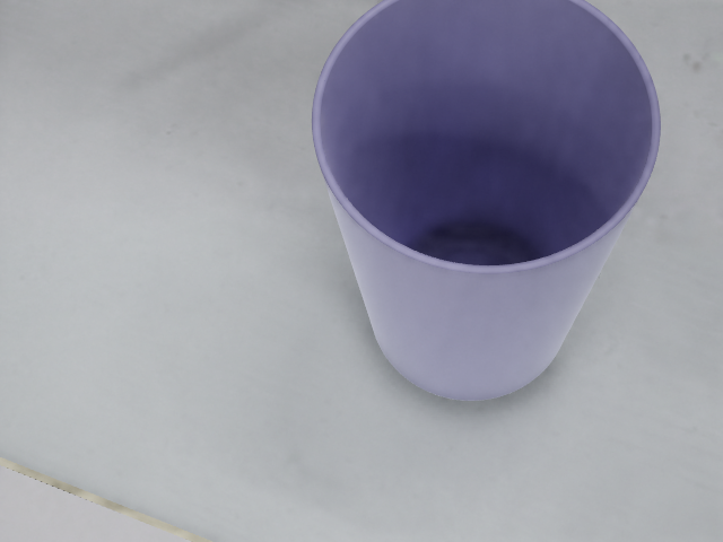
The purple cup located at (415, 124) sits 431mm from the camera.
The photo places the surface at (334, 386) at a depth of 470mm.
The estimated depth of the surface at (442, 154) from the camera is 449mm.
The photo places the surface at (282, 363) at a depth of 474mm.
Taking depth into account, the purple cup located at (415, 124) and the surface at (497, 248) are 70mm apart.
